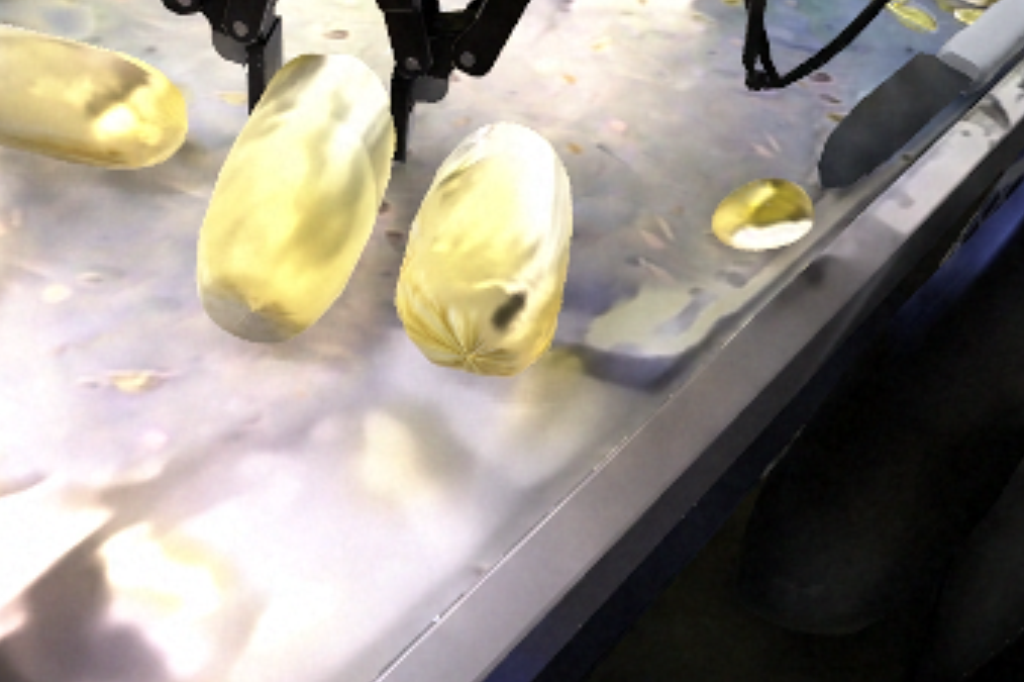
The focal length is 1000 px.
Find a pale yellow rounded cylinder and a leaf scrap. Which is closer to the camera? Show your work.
Pale yellow rounded cylinder: at (292, 159), depth ~ 30.5 cm
Leaf scrap: at (737, 222), depth ~ 37.8 cm
Compare the depths: 30.5 < 37.8
Answer: pale yellow rounded cylinder
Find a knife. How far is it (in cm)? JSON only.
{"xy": [961, 74], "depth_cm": 46.6}
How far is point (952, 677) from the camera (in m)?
1.051
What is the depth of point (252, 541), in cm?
27.5
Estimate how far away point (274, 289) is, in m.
0.287
